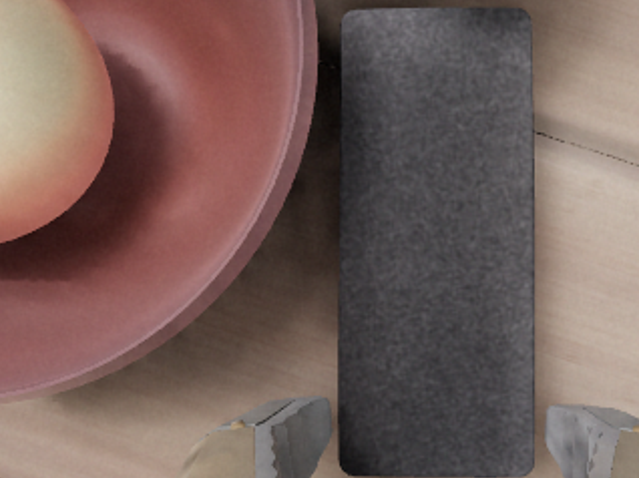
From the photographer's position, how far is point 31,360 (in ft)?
0.52

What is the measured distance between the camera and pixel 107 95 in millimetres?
177

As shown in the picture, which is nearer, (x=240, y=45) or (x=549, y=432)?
(x=549, y=432)

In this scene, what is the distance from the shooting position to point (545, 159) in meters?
0.18

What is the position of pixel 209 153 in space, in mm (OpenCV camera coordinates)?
(-30, -25, 197)

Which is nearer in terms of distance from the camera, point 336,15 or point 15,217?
point 15,217

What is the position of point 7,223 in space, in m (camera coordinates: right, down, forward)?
(-0.070, -0.004, 0.167)

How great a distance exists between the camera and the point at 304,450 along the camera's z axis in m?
0.15

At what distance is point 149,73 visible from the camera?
0.20m

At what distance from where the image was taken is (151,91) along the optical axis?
0.668 ft

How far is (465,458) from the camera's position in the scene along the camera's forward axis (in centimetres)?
16.0

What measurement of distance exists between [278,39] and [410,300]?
0.249ft

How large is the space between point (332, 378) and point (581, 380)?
7.5cm

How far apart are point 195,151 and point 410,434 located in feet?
0.34

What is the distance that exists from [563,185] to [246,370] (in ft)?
0.36

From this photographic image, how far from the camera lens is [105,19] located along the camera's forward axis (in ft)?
0.68
